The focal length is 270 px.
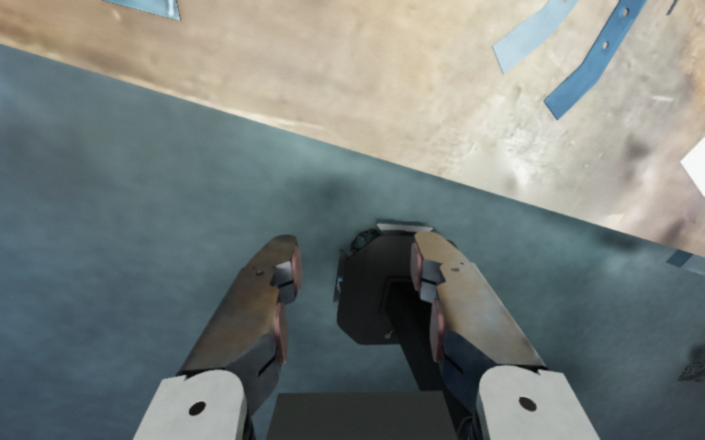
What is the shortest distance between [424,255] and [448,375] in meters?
0.07

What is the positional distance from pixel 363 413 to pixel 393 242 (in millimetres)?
943

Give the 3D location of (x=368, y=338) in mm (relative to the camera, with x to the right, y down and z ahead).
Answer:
(69, 508, 1139)

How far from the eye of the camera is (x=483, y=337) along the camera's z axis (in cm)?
11.1

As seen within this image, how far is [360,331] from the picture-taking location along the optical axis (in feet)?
3.67

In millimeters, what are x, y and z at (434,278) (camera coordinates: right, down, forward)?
(55, 39, 177)

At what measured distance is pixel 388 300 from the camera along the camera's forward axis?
1045 mm

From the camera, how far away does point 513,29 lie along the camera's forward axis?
0.29 metres

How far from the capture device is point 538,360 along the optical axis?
10.0 centimetres

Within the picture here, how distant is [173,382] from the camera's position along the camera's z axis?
0.316ft

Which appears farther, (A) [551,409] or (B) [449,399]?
(B) [449,399]

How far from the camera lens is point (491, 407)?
0.09 metres

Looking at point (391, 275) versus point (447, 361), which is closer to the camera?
point (447, 361)

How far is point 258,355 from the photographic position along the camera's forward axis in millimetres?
117

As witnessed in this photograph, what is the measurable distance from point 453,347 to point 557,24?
382 millimetres

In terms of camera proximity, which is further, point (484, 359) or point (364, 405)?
point (484, 359)

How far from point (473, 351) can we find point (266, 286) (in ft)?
0.35
